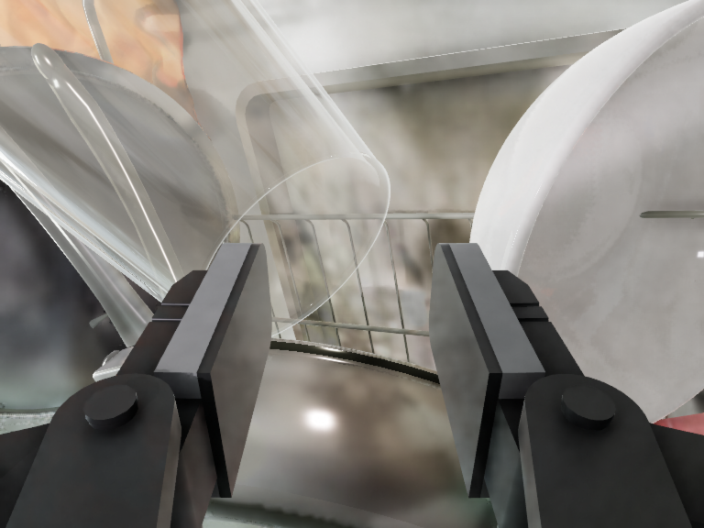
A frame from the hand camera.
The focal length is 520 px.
Straight-line distance, the spot at pixel x=544, y=94 to the spot at pixel x=124, y=372? In cm, please. A rough figure will do. Number only. Answer: 13
Is the spot at pixel x=227, y=402 nearer to the camera than the spot at pixel x=351, y=56, or the other way round? Answer: spot at pixel x=227, y=402
Of the spot at pixel x=485, y=200 and the spot at pixel x=124, y=372, which sits deeper in the scene? Answer: spot at pixel x=485, y=200
